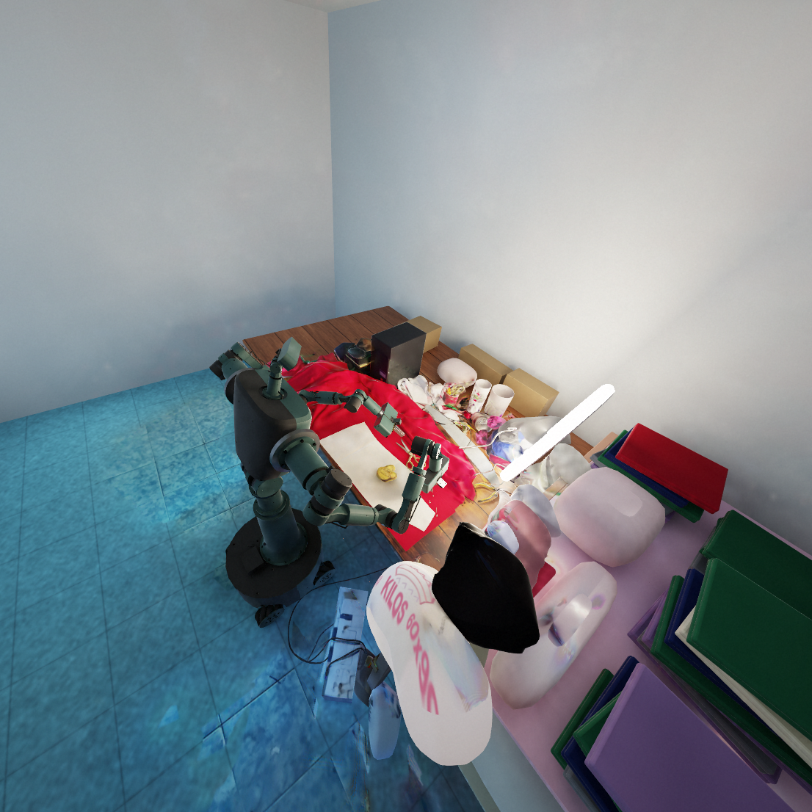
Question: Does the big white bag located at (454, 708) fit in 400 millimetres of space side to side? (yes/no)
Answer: yes

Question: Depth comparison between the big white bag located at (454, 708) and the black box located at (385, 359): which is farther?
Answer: the black box

